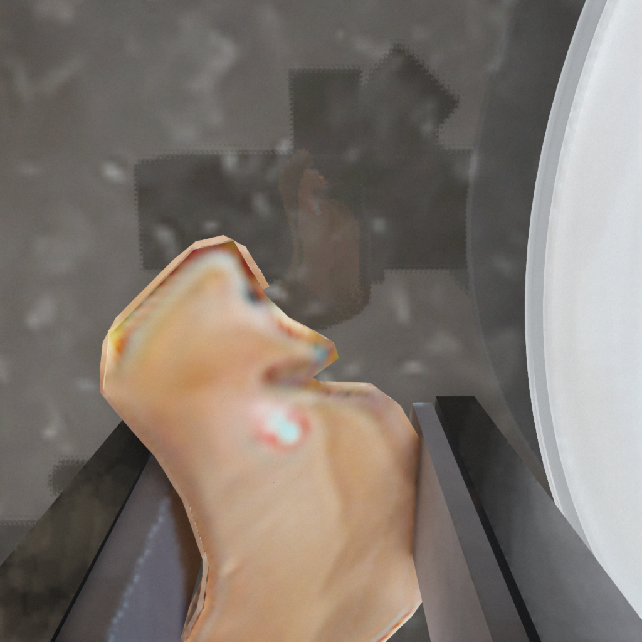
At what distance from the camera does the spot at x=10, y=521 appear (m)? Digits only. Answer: 0.151
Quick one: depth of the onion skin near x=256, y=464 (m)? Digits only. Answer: 0.058
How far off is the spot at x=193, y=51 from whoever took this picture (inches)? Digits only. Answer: 5.0
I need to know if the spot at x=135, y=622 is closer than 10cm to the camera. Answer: Yes
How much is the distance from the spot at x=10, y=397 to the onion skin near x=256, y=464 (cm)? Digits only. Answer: 10.3
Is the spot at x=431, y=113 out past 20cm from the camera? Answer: No
